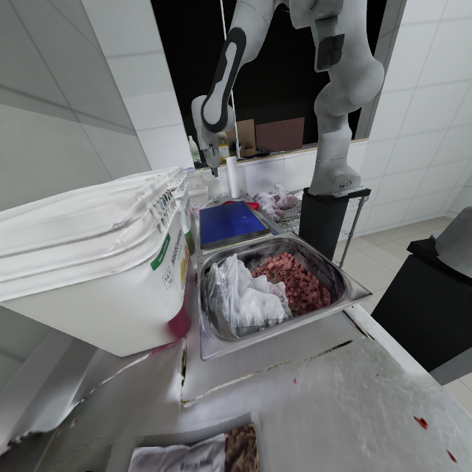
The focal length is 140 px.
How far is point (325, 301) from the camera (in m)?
0.319
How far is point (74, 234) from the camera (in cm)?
14.9
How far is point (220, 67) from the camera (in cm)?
44.5
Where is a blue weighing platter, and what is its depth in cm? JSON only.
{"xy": [227, 216], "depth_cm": 59.2}
